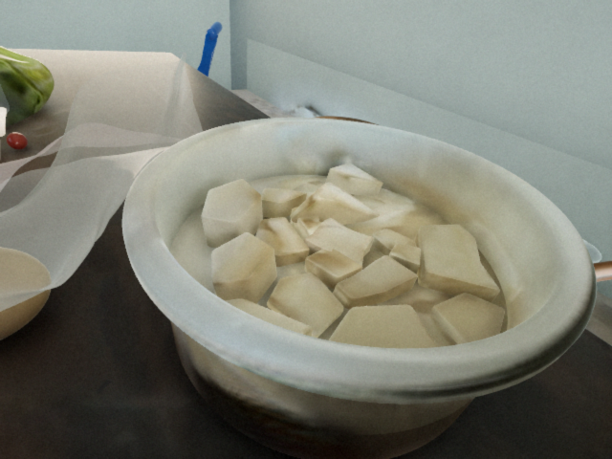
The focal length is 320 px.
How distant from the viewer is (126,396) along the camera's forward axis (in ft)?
0.554

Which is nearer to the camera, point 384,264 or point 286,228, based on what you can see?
point 384,264

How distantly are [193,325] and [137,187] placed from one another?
0.290ft

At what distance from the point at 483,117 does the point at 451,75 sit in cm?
24.6

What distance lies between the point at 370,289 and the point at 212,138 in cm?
14.1

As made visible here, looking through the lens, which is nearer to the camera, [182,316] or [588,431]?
[182,316]

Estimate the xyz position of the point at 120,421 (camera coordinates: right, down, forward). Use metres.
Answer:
(-0.092, 0.095, 0.159)

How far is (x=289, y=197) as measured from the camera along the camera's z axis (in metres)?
0.223

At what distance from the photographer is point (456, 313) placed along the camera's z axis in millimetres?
166

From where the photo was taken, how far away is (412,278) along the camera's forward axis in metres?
0.174

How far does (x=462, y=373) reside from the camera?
0.089 meters

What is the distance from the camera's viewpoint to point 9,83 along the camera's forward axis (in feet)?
1.298

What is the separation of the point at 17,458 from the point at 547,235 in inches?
10.54

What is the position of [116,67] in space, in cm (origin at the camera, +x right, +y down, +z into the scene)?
(-42.4, -36.2, 71.8)

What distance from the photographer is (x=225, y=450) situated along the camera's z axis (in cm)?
15.4

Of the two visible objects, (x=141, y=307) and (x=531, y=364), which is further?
(x=141, y=307)

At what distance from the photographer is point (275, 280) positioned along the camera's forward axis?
0.176m
